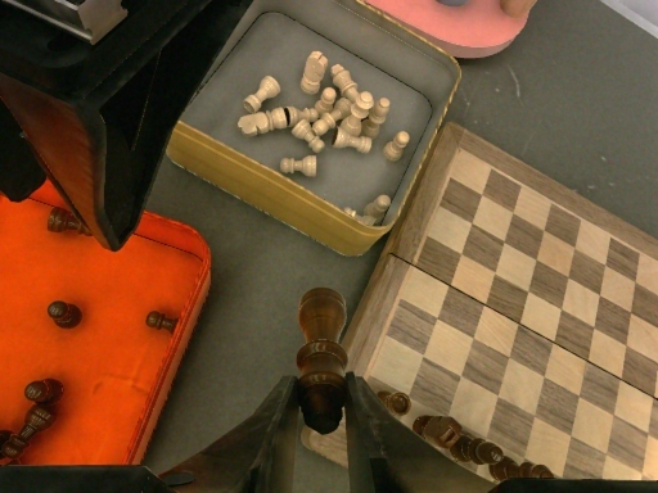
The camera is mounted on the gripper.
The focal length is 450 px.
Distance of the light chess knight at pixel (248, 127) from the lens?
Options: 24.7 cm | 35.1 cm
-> 35.1 cm
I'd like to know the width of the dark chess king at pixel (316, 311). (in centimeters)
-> 1.7 cm
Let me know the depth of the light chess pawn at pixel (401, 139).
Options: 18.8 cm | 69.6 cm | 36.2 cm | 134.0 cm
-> 36.2 cm
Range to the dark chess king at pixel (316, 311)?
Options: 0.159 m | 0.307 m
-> 0.159 m
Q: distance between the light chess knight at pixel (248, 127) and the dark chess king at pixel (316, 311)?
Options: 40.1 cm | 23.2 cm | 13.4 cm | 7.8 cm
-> 23.2 cm
